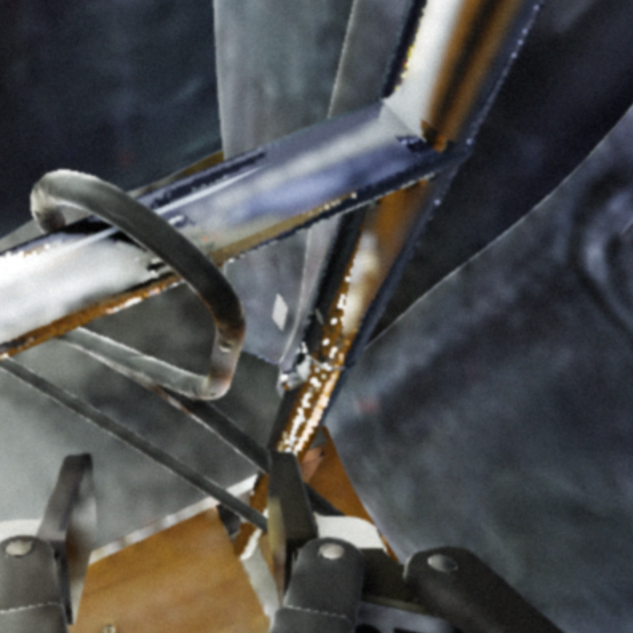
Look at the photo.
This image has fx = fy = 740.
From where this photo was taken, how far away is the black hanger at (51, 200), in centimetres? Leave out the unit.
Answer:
15.2
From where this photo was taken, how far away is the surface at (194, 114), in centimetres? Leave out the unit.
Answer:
47.0
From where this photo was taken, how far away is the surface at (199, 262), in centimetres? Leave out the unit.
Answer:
14.7
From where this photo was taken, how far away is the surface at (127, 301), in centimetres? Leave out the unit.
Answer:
15.4
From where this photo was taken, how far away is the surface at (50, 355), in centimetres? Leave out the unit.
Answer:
57.4
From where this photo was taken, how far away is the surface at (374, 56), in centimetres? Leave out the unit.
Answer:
22.6
